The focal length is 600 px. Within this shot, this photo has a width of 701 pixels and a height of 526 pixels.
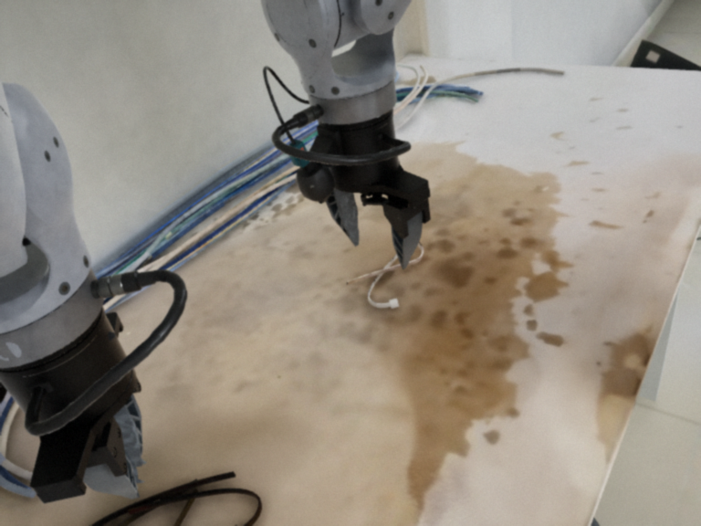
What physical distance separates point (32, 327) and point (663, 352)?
1221mm

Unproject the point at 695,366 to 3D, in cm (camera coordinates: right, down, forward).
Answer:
(78.0, 23.4, 136.2)

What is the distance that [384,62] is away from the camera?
1.651 feet

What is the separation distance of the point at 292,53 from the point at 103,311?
0.252 m

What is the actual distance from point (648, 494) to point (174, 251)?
3.257 feet

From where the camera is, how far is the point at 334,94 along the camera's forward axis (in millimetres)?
488

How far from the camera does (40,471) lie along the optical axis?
1.101ft

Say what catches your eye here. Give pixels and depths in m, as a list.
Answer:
- black zip tie [104, 520]: 0.463 m
- cream cable [162, 263]: 0.723 m

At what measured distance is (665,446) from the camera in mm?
1219

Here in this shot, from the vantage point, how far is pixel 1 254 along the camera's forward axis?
0.235 meters

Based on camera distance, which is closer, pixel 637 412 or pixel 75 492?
pixel 75 492

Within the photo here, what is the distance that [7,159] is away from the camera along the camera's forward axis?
210 mm

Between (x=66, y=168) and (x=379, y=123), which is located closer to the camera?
(x=66, y=168)

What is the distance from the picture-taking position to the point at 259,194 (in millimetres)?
817

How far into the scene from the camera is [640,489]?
3.790ft

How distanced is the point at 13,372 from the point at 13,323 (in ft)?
0.135

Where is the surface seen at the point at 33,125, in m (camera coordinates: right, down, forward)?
(-0.146, -0.063, 0.278)

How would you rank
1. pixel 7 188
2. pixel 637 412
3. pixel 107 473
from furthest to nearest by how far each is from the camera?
1. pixel 637 412
2. pixel 107 473
3. pixel 7 188
